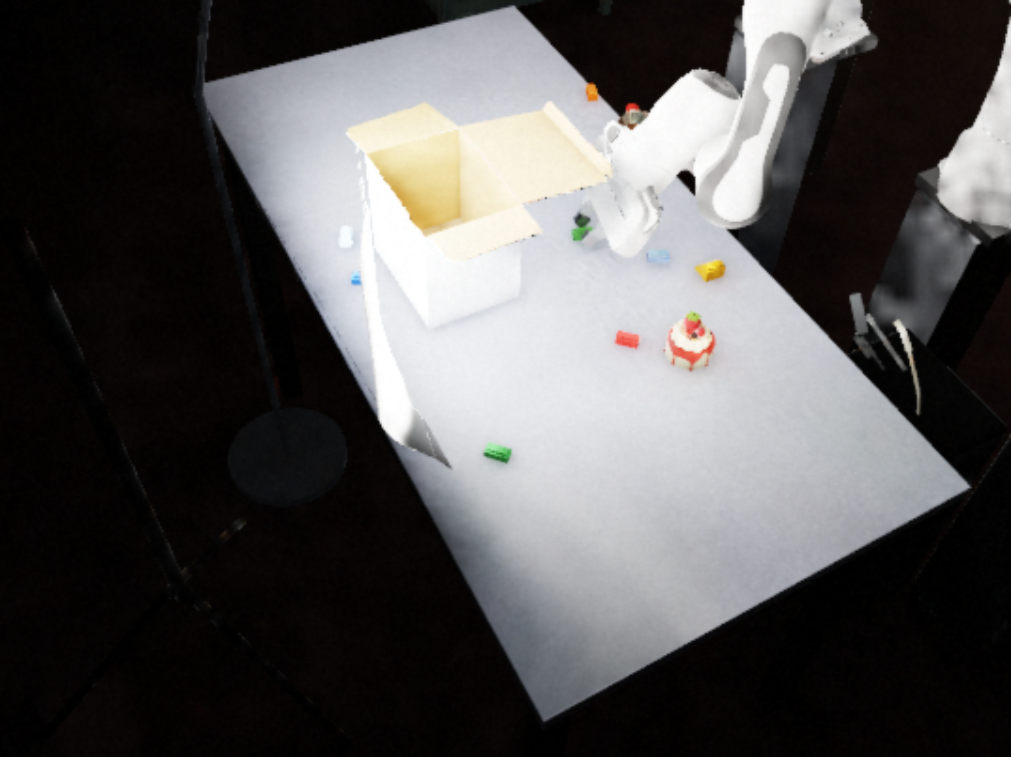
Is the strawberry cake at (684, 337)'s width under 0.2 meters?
yes

